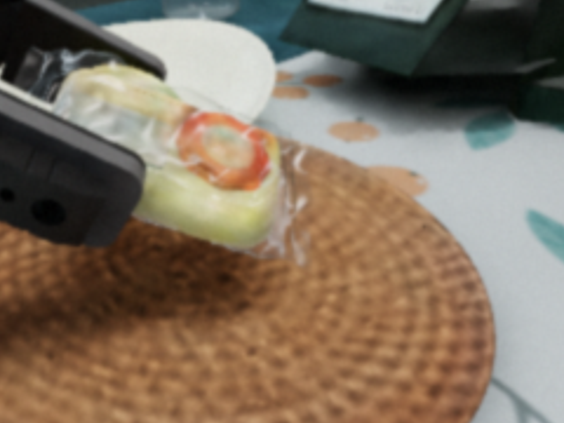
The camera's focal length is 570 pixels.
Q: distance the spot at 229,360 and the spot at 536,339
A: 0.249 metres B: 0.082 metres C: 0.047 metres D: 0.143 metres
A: B
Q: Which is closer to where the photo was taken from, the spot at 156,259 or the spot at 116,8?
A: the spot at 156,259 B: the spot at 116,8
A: A
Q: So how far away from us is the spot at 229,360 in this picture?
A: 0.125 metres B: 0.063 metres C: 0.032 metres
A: A
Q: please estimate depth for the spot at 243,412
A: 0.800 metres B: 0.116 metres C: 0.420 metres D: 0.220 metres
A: B
